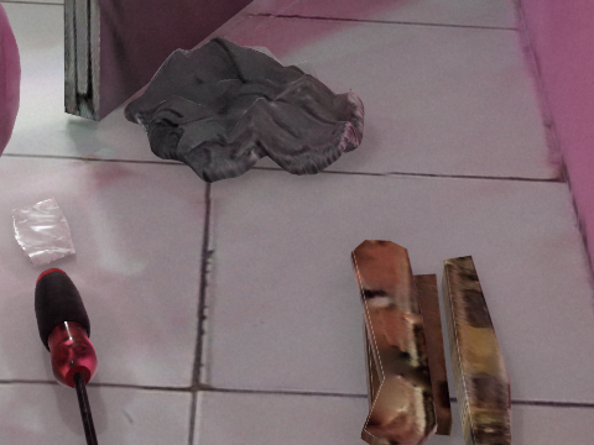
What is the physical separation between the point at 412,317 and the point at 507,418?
0.380ft

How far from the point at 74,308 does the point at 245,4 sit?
570mm

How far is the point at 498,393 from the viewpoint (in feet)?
3.424

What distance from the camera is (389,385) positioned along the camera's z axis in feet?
3.412

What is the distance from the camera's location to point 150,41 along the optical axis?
55.14 inches

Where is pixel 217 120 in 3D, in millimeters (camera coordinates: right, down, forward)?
(-62, -80, 1311)

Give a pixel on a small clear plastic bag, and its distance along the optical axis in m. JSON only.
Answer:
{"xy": [45, 223], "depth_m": 1.221}

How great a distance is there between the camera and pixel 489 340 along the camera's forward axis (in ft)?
3.591

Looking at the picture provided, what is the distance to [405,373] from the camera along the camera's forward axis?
105.1 centimetres

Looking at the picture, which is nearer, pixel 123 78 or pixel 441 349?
pixel 441 349

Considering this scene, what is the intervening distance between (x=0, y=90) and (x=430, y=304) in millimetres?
574

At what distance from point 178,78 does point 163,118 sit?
0.047 meters

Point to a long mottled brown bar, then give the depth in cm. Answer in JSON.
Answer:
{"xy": [484, 402], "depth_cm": 103.5}

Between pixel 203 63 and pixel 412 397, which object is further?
pixel 203 63

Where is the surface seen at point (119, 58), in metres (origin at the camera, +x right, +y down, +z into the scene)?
(-0.143, -0.132, 1.356)

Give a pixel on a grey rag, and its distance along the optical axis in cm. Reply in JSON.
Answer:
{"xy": [264, 115], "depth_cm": 129.9}

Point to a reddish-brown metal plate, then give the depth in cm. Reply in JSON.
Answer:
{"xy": [407, 388], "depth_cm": 103.8}

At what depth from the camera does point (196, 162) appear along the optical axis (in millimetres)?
1289

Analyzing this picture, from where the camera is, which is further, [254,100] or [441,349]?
[254,100]

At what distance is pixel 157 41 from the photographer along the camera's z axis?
1.414 metres

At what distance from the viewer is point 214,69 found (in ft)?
4.542
